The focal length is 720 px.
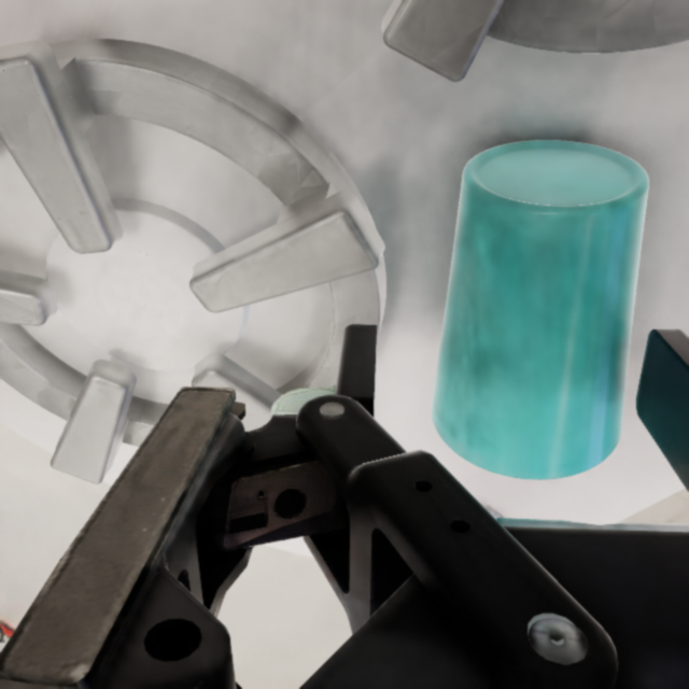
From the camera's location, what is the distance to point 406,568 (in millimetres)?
105

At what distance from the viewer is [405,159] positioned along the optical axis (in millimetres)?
175

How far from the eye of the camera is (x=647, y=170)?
0.556ft

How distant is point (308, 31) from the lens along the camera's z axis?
6.24 inches

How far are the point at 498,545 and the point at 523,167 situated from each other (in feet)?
0.319

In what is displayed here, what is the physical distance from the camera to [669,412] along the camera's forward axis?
5.96 inches

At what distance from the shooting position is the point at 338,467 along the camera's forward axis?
0.108 metres

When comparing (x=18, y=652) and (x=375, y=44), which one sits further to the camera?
(x=375, y=44)

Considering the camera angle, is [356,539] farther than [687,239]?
No

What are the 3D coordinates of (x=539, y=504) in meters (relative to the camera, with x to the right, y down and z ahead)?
(0.069, 0.056, 0.253)

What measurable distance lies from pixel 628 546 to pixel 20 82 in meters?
0.140

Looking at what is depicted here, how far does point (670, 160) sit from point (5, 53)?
147mm

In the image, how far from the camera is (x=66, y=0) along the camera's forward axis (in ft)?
0.527

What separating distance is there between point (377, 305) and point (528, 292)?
52 mm

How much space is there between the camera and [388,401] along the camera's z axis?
0.230m

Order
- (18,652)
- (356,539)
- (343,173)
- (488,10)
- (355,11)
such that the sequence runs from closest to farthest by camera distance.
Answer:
(18,652) < (356,539) < (488,10) < (355,11) < (343,173)

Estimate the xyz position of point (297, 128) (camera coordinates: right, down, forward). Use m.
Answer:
(-0.011, -0.051, 0.169)
